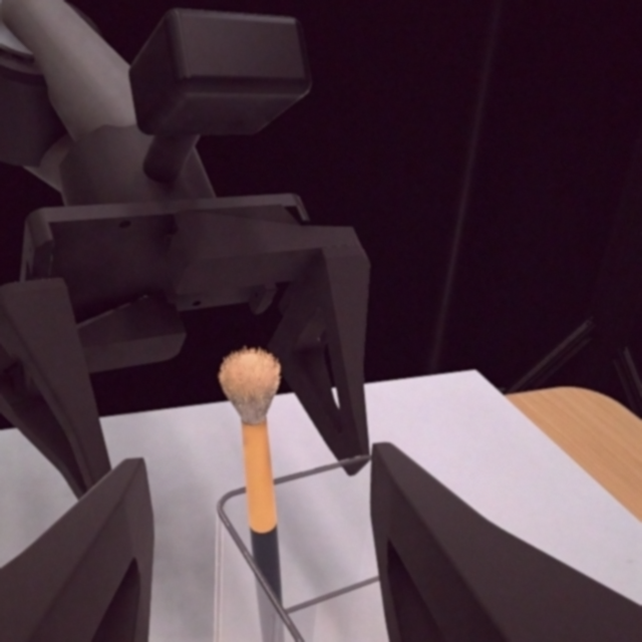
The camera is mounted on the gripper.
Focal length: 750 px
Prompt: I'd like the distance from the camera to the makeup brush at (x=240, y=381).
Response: About 16.8 centimetres.

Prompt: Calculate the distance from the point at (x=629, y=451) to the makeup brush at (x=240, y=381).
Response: About 38.6 centimetres.

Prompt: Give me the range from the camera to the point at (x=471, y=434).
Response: About 44.3 centimetres.

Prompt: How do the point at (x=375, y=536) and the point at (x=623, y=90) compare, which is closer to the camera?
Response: The point at (x=375, y=536).

